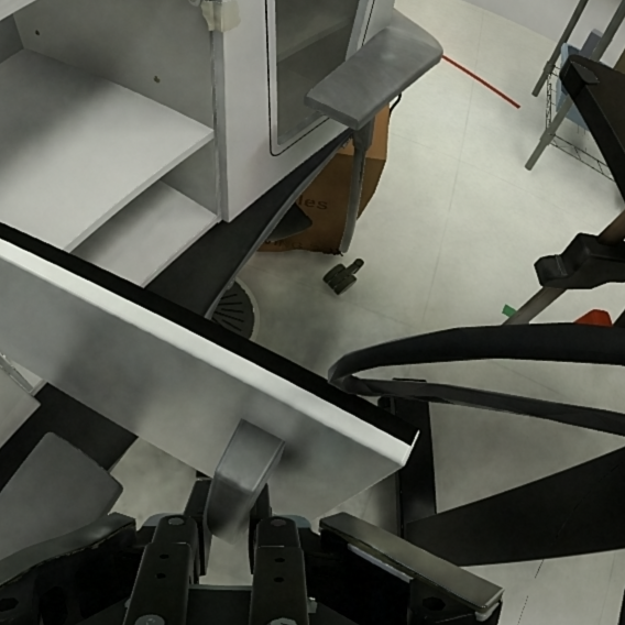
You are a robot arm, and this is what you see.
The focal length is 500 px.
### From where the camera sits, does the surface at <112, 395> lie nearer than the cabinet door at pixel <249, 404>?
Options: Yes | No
No

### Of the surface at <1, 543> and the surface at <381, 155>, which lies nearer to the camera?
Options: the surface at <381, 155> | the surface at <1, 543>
the surface at <1, 543>

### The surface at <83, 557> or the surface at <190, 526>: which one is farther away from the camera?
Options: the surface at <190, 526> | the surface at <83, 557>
the surface at <190, 526>

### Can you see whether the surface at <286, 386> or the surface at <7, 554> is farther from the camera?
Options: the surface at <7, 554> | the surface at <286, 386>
the surface at <7, 554>

